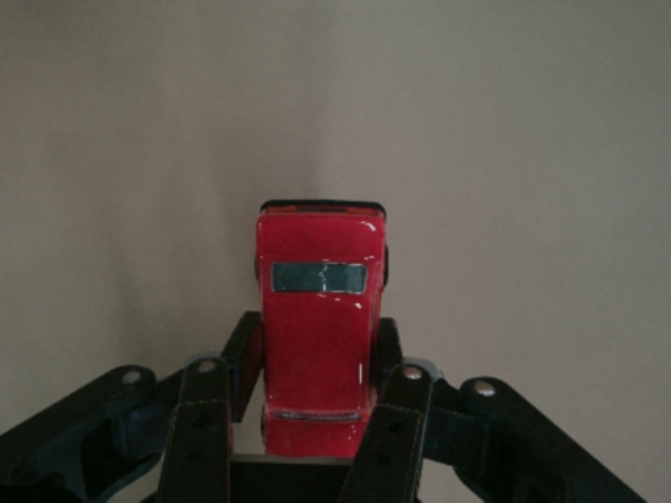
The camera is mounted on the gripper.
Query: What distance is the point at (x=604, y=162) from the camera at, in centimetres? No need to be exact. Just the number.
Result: 22
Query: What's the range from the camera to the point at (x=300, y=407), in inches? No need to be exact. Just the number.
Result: 5
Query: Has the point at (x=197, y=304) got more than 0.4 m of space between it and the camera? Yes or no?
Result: no
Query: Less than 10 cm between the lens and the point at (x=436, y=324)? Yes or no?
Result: no
